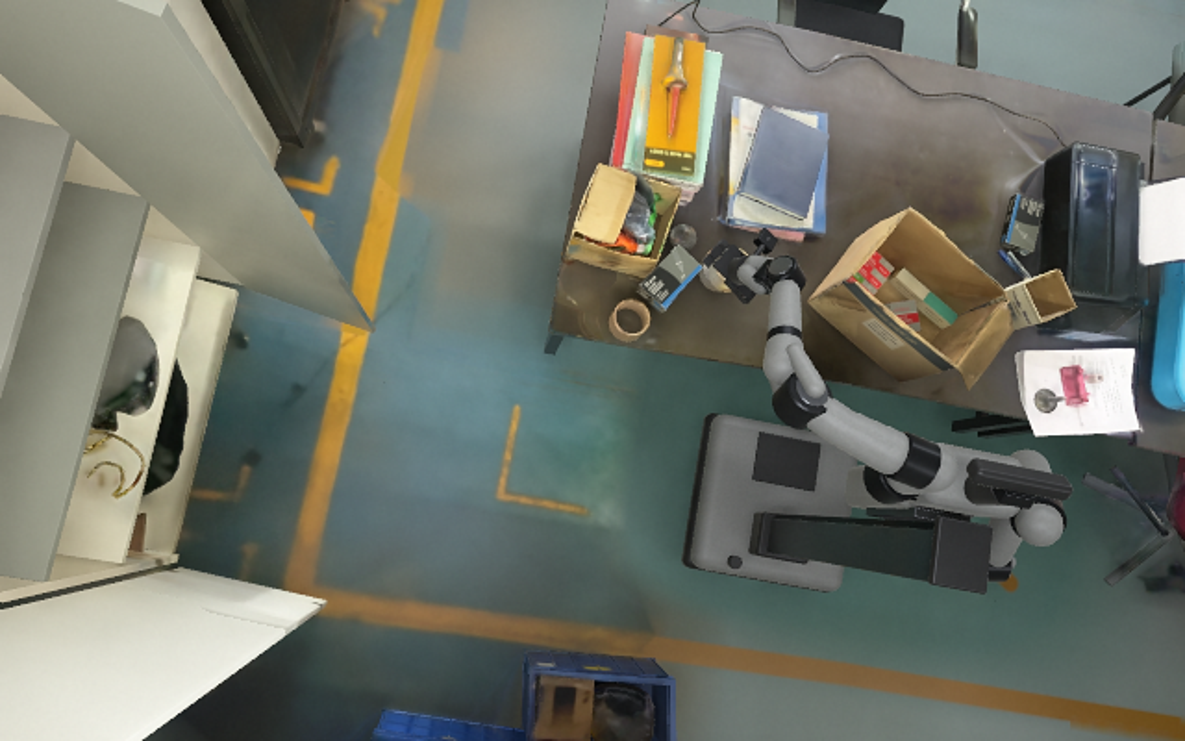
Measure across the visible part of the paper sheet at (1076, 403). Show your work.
Real span ≈ 21.4 cm
Opposite edges: (1075, 350), (1077, 435)
Span in the image = √((1077 - 1075)² + (435 - 350)²) = 85 px
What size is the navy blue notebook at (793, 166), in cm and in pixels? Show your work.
Real span ≈ 18.4 cm
Opposite edges: (748, 152), (818, 174)
Span in the image = √((818 - 748)² + (174 - 152)²) = 73 px
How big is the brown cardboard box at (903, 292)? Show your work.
Real span ≈ 41.6 cm
Opposite edges: (850, 246), (988, 365)
Span in the image = √((988 - 850)² + (365 - 246)²) = 182 px
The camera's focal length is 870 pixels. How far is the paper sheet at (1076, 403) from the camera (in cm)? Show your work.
Distance = focal length × real span / span in the image = 870 × 21.4 / 85 = 219.0 cm
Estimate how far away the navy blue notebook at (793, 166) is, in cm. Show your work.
Distance = focal length × real span / span in the image = 870 × 18.4 / 73 = 219.3 cm
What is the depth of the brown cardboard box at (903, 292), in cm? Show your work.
Distance = focal length × real span / span in the image = 870 × 41.6 / 182 = 198.9 cm
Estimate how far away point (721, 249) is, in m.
1.842
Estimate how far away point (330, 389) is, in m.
2.705
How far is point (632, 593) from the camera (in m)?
2.738
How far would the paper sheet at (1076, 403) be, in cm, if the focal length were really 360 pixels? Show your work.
Distance = focal length × real span / span in the image = 360 × 21.4 / 85 = 90.6 cm
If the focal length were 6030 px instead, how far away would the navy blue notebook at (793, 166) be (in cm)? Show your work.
Distance = focal length × real span / span in the image = 6030 × 18.4 / 73 = 1519.9 cm
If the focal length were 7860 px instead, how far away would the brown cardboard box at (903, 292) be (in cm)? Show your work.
Distance = focal length × real span / span in the image = 7860 × 41.6 / 182 = 1796.6 cm
